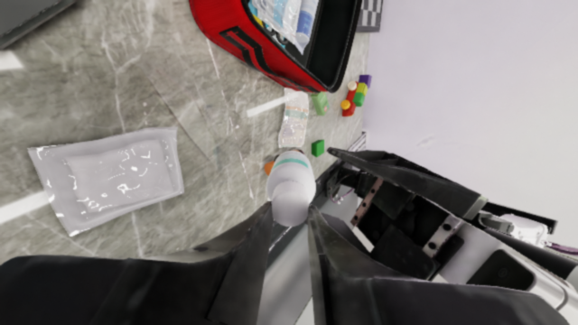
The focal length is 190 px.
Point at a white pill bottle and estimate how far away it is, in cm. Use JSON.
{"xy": [278, 174], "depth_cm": 15.9}
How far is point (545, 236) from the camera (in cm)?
33.1
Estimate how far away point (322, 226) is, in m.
0.095
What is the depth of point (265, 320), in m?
0.547
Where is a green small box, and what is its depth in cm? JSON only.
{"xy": [319, 106], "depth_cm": 47.5}
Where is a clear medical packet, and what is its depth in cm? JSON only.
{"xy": [287, 134], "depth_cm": 40.5}
